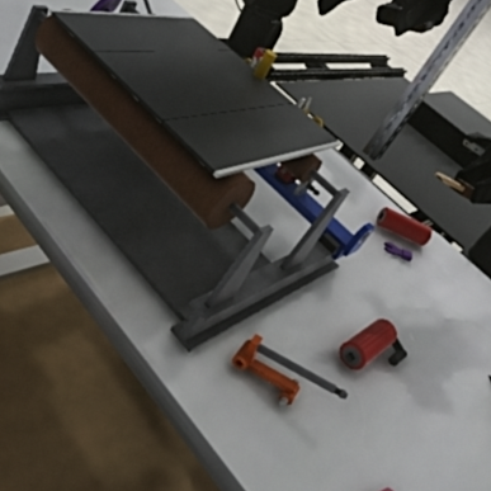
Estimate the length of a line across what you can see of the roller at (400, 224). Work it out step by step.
True span: about 8.0 cm
Edges: (378, 214), (429, 238)
Span in pixels = sqrt((429 - 378)^2 + (238 - 214)^2) = 56 px
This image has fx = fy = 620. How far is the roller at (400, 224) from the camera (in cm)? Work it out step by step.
Distance = focal length * true span / span in pixels = 620 * 8.0 / 56 = 88.6 cm
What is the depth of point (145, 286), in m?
0.60
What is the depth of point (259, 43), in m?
1.20
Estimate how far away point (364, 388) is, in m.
0.62
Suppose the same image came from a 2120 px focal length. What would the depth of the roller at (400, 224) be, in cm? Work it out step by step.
Distance = focal length * true span / span in pixels = 2120 * 8.0 / 56 = 302.9 cm
